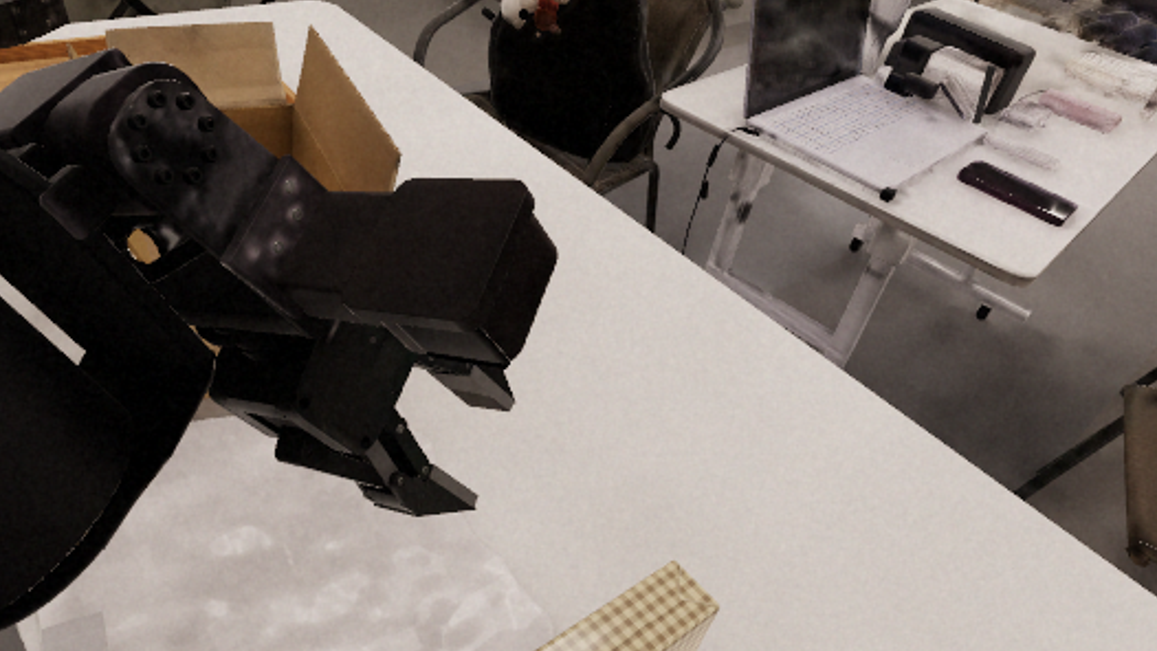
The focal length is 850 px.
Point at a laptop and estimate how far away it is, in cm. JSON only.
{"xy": [900, 139], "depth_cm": 132.4}
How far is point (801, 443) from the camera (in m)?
0.63
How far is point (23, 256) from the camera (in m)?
0.26
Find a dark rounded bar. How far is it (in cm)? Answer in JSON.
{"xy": [1004, 192], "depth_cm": 122.7}
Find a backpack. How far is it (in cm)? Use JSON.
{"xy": [546, 38], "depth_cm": 162.1}
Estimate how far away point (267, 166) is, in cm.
25.7
